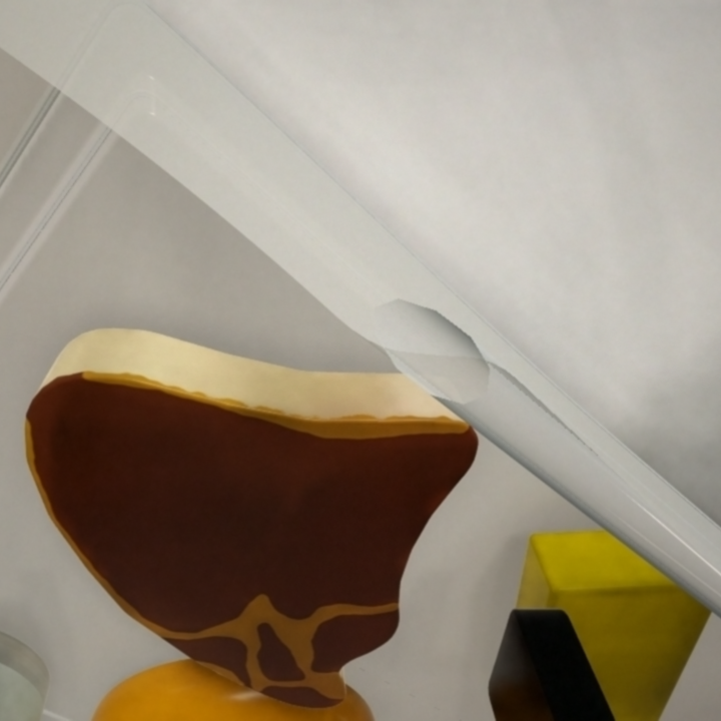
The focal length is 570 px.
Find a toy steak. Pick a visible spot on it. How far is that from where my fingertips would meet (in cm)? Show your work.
Where the fingertips would meet: pixel (237, 592), depth ≈ 9.4 cm
Toy steak: pixel (313, 488), depth ≈ 8.6 cm
Ahead = object depth - fingertip depth = 8.6 - 9.4 = -0.8 cm
Right of the fingertips ≈ 1.2 cm
Down from the fingertips ≈ -1.9 cm
Distance = sqrt(ahead^2 + right^2 + down^2) = sqrt((-0.8)^2 + 1.2^2 + (-1.9)^2) = 2.4 cm
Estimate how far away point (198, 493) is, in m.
0.09
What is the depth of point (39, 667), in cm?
13.0
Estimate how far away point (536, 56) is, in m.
0.07
